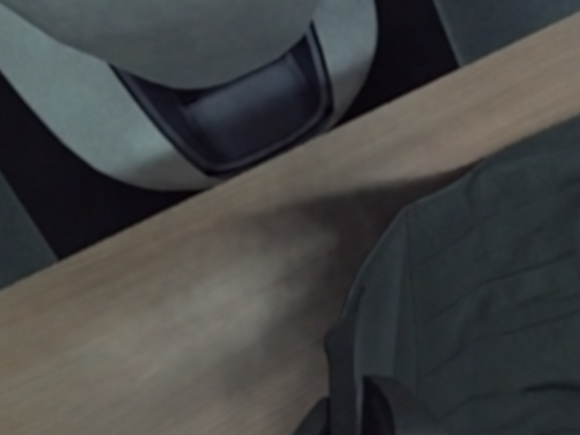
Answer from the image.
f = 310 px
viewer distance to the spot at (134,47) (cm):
18.3
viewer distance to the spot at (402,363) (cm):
22.4
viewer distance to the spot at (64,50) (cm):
48.0
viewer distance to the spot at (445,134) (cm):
24.9
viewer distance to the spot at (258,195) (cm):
25.3
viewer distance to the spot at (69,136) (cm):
52.4
